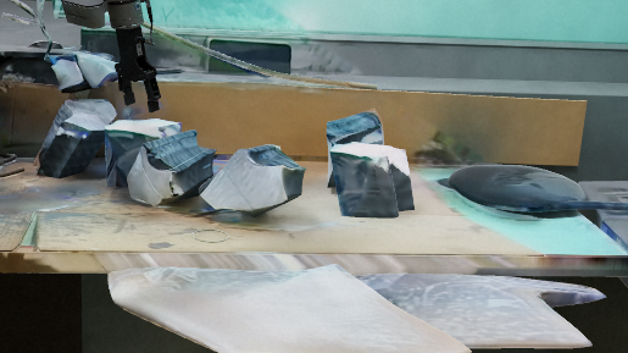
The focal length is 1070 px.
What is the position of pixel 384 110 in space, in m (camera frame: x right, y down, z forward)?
(0.140, -0.130, 2.128)

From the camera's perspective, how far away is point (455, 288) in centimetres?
157.1

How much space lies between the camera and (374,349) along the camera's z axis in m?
1.320

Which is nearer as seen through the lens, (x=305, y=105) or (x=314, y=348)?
(x=314, y=348)

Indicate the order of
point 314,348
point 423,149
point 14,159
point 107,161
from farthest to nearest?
1. point 423,149
2. point 14,159
3. point 107,161
4. point 314,348

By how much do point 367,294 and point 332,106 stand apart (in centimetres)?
73.1

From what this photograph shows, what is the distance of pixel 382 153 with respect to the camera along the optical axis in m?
1.810

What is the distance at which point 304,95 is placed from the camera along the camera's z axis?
210.1cm

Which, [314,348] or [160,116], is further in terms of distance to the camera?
[160,116]

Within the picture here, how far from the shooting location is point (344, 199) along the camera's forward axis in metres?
1.788

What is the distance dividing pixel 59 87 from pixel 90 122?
86 millimetres

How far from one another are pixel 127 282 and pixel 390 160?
21.28 inches

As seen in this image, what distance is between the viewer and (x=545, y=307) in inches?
60.47

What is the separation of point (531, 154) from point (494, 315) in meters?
0.760

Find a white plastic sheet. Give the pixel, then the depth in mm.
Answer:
(184, 302), 1421 mm

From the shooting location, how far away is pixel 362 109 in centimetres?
212.2

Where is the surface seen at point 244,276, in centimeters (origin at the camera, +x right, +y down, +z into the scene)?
(-9.9, 14.3, 153.1)

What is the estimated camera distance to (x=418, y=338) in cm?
134.7
